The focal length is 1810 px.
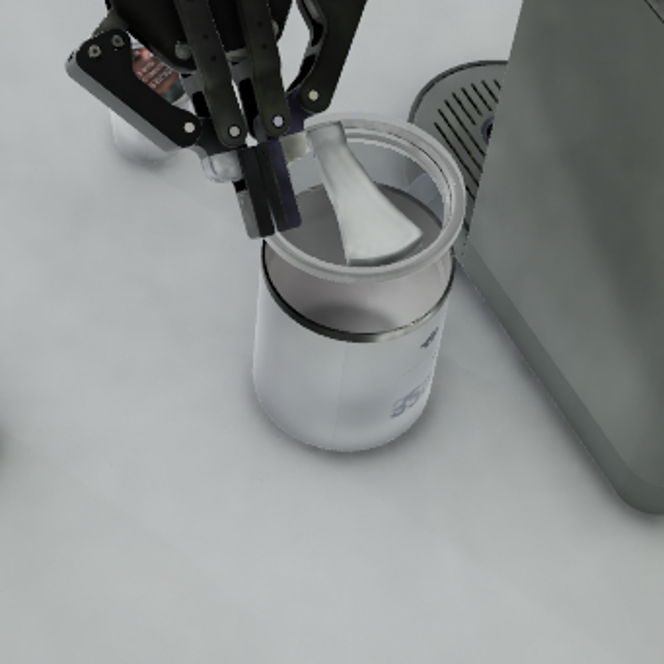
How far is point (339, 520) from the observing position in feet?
2.75

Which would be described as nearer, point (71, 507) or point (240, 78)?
point (240, 78)

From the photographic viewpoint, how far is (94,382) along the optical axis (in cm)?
87.2

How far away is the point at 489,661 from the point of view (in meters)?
0.80

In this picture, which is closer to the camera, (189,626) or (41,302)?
(189,626)

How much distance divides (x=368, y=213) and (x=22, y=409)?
0.669ft

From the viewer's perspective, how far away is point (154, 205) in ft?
3.08

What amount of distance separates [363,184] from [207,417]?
153mm

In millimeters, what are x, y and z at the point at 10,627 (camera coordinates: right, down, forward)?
(-140, 129, 792)

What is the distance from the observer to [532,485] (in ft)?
2.82

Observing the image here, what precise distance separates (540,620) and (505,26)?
0.38m

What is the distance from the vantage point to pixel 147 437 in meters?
0.86

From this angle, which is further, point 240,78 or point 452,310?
point 452,310

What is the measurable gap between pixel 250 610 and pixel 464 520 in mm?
111

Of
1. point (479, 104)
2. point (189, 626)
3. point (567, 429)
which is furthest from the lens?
point (479, 104)

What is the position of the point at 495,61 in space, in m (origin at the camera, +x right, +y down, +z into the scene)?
(0.088, -0.146, 0.981)

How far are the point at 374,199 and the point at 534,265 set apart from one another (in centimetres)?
11.0

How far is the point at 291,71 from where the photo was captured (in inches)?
39.58

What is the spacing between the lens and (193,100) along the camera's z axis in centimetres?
75.8

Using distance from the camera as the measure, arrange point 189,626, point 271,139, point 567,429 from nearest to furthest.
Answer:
1. point 271,139
2. point 189,626
3. point 567,429

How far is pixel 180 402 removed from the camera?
34.24 inches

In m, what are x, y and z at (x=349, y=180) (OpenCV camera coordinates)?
(0.008, -0.065, 0.783)

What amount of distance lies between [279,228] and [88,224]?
0.20m
